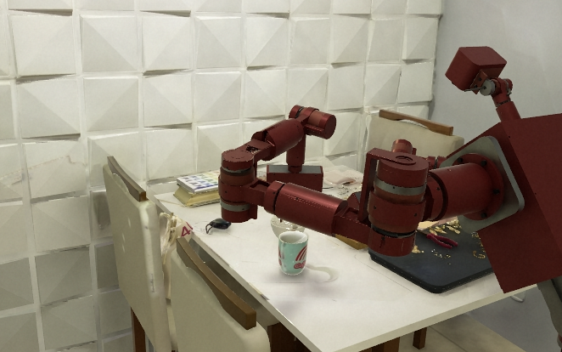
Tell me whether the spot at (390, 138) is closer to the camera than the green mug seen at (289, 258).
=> No.
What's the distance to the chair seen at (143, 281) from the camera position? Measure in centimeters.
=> 178 centimeters.
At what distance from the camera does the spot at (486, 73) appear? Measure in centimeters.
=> 128 centimeters.
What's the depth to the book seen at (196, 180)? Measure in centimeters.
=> 219 centimeters.
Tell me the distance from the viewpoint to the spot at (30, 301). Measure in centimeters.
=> 214 centimeters.
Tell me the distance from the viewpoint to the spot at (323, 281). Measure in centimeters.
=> 163 centimeters.
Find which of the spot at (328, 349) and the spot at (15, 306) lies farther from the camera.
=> The spot at (15, 306).
